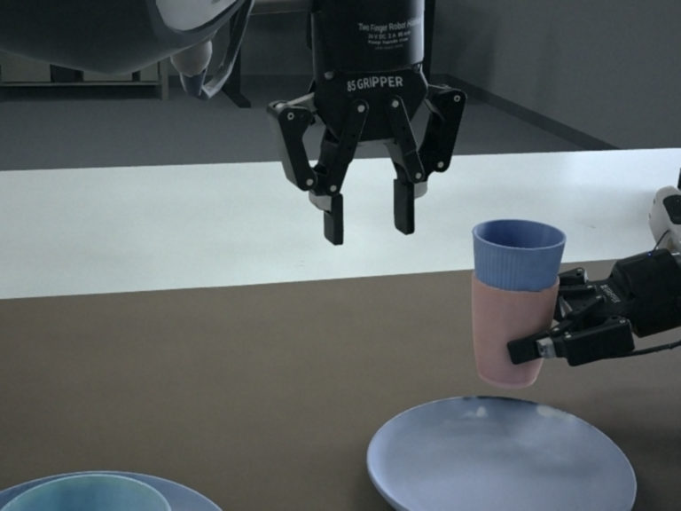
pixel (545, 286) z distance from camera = 34 inches
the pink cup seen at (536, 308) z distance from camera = 34 inches
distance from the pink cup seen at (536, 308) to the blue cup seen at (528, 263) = 2 inches
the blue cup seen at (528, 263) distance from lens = 33 inches
